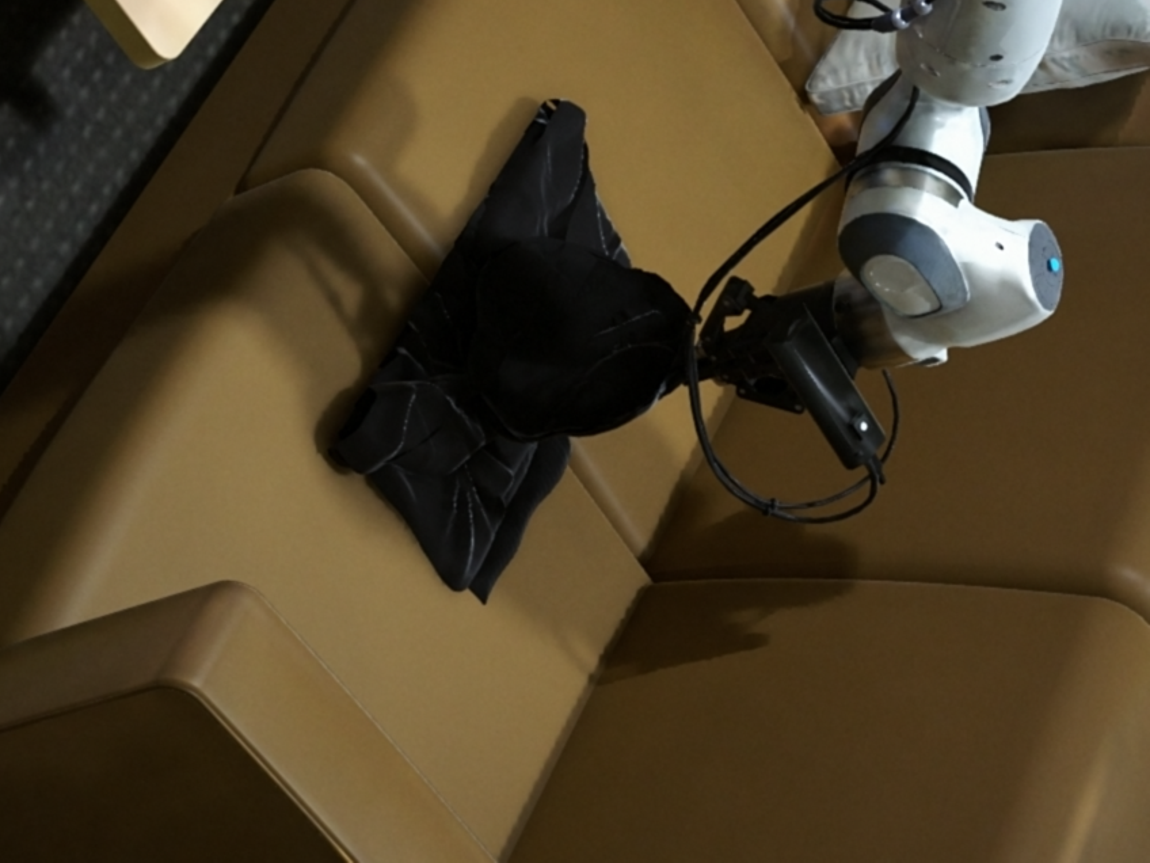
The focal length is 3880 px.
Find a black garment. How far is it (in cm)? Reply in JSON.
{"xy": [473, 437], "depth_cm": 315.8}
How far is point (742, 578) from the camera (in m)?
3.362
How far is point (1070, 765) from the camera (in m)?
3.049
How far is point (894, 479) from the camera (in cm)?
335.2
